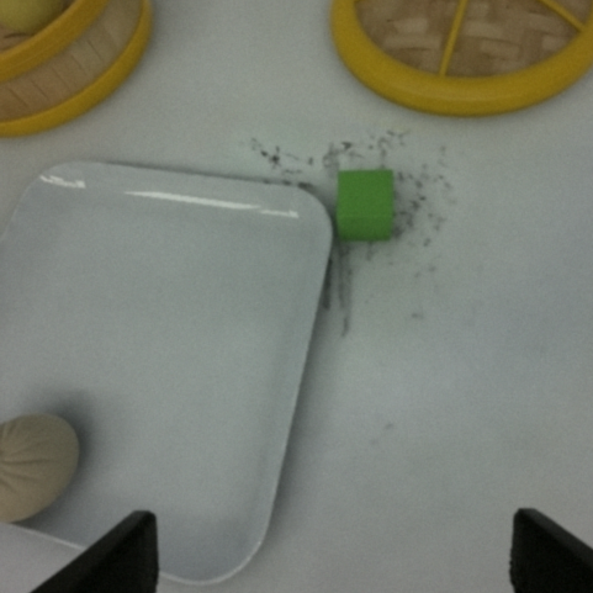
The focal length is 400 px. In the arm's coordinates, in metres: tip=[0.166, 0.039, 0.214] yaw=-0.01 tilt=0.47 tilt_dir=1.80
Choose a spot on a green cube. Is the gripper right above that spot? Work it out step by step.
Green cube: pixel (369, 208)
Spot straight below the gripper: (350, 478)
Error right in the picture ≈ 0.017 m
Error up in the picture ≈ 0.148 m
Picture right, in the arm's axes = (cos(yaw), sin(yaw)) = (cos(-0.01), sin(-0.01)) = (1.000, -0.010)
Picture up, in the arm's axes = (-sin(yaw), cos(yaw)) = (0.010, 1.000)
Move = error right × picture right + error up × picture up = 0.017 × (1.000, -0.010) + 0.148 × (0.010, 1.000) = (0.018, 0.148) m
New position = tip + move = (0.166, 0.039) + (0.018, 0.148) = (0.184, 0.187) m
Length of the move = √(0.018² + 0.148²) = 0.149 m
Lined up (within 0.02 m)? 0.149 ≥ 0.02, so no
